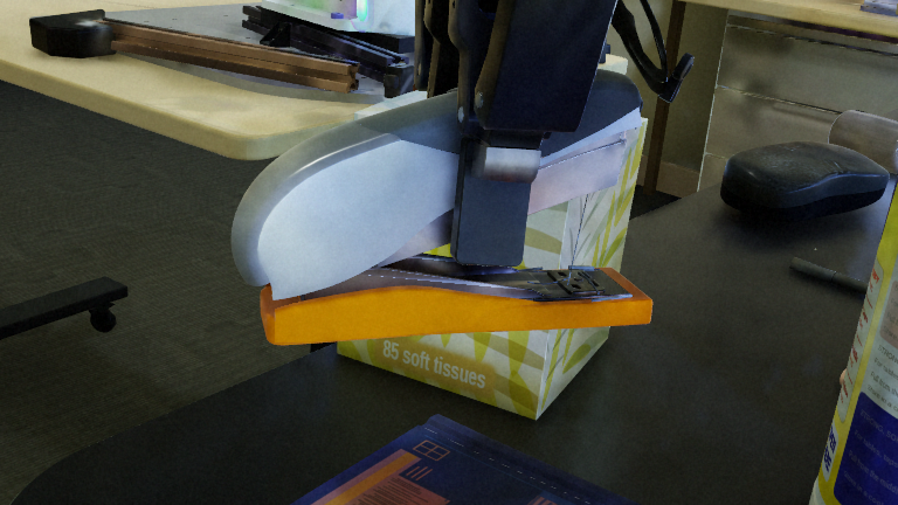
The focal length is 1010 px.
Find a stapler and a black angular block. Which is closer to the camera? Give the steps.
Stapler: at (301, 218), depth ≈ 29.2 cm
Black angular block: at (87, 37), depth ≈ 96.8 cm
Depths: 29.2 < 96.8
Closer: stapler
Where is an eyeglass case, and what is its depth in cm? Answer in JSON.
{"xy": [773, 195], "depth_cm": 77.2}
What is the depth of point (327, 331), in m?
0.30
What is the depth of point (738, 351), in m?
0.58
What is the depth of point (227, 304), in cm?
224.9
